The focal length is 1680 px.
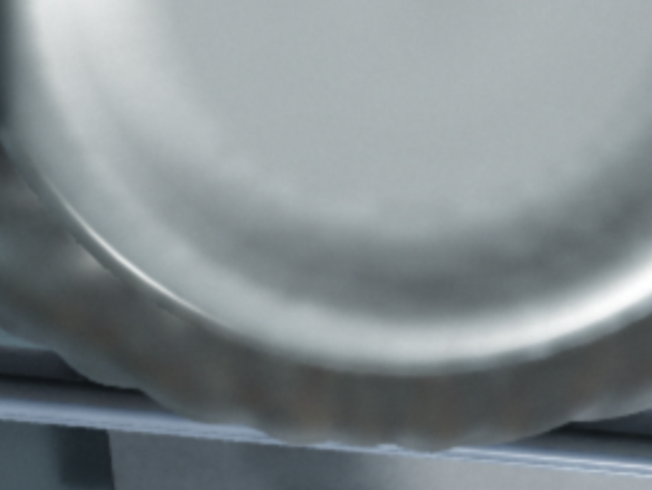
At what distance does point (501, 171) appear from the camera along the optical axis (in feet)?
0.355

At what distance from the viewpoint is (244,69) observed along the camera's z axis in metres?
0.106

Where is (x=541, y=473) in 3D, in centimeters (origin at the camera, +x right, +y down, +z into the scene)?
(12.9, 13.7, 100.4)

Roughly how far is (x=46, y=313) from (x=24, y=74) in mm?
27

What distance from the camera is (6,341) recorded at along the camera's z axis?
200 millimetres

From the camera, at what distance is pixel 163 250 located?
0.358 ft

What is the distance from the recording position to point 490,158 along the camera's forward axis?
0.354 feet

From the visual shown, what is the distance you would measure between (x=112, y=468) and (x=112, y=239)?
36.27 inches

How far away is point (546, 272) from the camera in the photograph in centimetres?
11.0

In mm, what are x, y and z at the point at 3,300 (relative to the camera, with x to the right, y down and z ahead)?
(-24, 4, 129)

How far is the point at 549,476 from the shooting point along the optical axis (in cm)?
100.5

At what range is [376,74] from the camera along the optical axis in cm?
10.6

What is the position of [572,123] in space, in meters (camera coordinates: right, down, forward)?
(0.016, -0.008, 0.106)

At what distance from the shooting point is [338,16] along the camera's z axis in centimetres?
10.4
